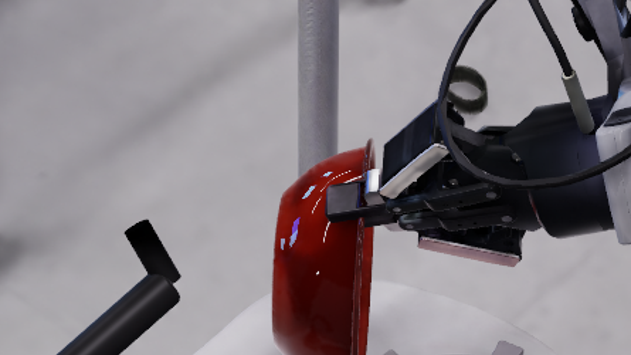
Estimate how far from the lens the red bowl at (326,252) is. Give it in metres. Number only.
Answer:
1.84
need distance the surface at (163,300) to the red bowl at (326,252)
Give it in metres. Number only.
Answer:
0.68
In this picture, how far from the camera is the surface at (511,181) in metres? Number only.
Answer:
1.71
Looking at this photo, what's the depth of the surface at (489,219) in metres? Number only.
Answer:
1.82
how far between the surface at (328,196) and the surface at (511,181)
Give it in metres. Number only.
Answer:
0.17
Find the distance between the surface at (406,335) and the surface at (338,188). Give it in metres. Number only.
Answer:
0.27
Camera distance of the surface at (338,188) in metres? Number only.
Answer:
1.85
